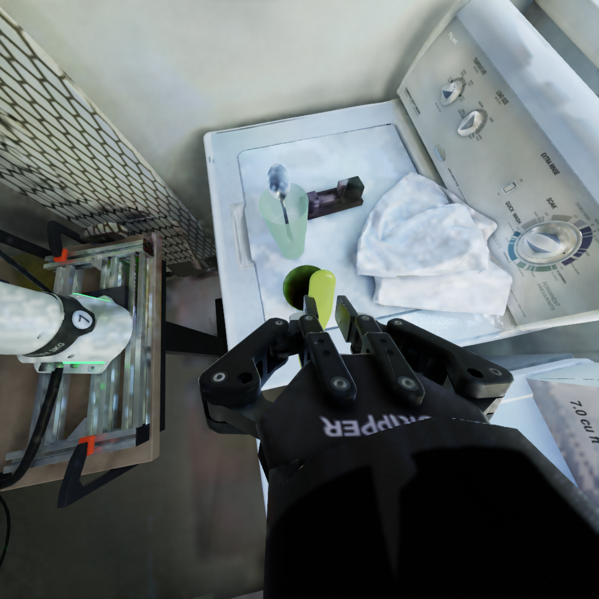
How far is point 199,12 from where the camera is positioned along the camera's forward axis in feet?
1.398

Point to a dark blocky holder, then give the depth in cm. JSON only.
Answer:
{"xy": [351, 195], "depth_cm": 46.2}

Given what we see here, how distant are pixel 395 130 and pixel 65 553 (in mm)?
2310

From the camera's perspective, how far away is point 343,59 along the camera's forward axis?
54.0cm

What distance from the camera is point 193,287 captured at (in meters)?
1.430

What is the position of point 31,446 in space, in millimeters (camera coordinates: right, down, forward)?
(-538, 296, 421)

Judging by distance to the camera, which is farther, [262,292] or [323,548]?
[262,292]

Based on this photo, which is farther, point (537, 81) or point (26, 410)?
point (26, 410)

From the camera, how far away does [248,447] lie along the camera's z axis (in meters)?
1.162

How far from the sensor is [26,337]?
1.082 feet

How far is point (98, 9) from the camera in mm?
399

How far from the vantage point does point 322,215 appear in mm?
482

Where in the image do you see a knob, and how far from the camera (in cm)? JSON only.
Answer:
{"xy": [464, 129], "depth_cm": 43.2}

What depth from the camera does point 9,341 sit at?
1.028 feet

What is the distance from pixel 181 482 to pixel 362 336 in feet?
5.075

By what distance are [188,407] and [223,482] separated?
17.20 inches

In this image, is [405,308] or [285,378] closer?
[285,378]

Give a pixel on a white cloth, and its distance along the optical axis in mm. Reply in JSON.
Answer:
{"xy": [453, 256], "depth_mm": 347}

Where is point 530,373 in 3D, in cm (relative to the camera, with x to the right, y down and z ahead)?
(42.8, 13.7, 38.7)

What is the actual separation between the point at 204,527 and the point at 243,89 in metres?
1.830

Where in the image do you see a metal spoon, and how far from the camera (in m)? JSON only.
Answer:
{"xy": [278, 179], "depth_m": 0.326}
